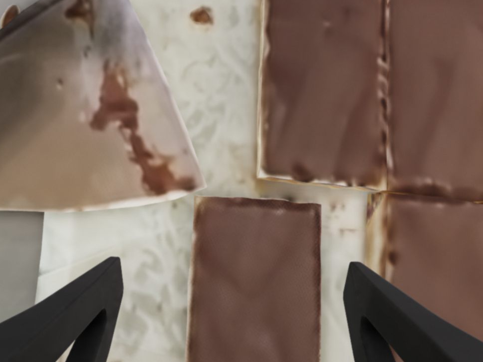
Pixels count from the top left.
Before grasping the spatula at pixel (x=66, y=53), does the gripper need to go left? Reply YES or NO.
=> YES
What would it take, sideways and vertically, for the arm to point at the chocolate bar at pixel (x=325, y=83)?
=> right 3.9 centimetres, then up 4.1 centimetres
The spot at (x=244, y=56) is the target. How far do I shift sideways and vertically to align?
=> right 0.4 centimetres, then up 4.7 centimetres
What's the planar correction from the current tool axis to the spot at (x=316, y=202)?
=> right 4.0 centimetres, then down 1.6 centimetres
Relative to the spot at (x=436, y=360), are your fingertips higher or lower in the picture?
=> higher
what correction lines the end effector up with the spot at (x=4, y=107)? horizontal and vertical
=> left 11.4 centimetres, then up 2.6 centimetres
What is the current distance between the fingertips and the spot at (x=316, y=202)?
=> around 8.2 centimetres
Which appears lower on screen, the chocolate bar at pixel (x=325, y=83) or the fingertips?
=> the fingertips
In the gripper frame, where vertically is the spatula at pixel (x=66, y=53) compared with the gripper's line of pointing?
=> up 4.9 centimetres
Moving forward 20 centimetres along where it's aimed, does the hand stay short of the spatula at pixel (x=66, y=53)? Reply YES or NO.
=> NO
